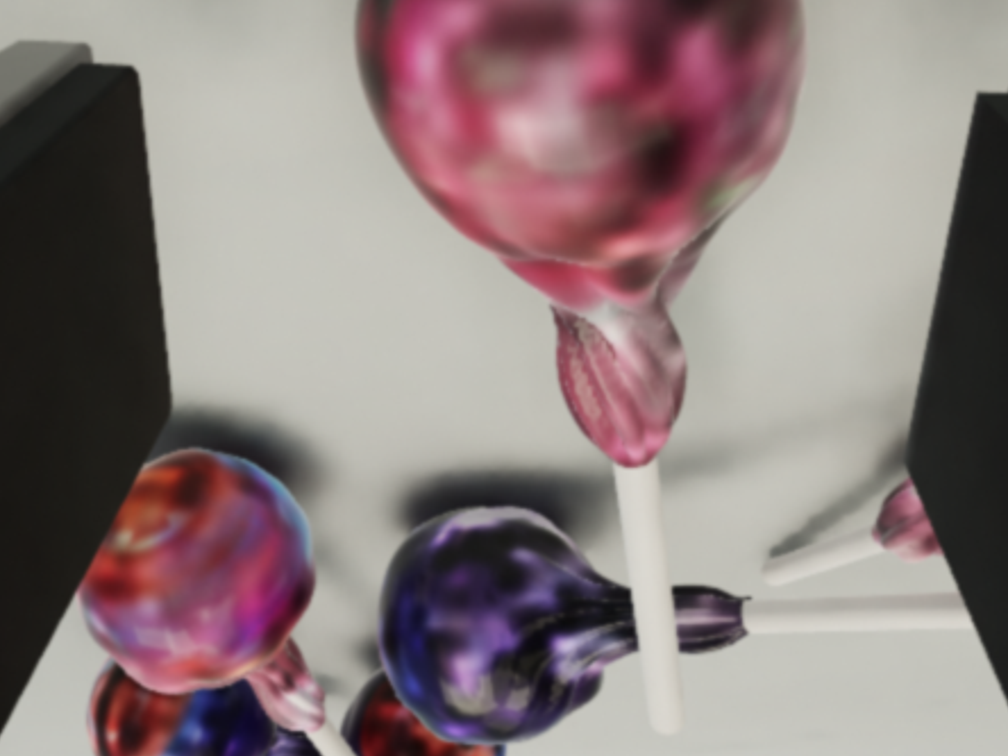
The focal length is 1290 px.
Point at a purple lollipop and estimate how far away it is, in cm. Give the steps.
Position in the image: (514, 582)
Edge pixels: (404, 540), (580, 707)
Apparent size = √((580 - 404)² + (707 - 540)²) = 243 px
True size ≈ 2.9 cm
Distance from the camera = focal length · true size / apparent size = 1290 · 2.9 / 243 = 15.4 cm
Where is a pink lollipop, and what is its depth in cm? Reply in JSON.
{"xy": [573, 87], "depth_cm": 6.8}
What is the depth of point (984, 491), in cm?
6.7
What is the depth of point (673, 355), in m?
0.092
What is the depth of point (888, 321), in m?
0.126
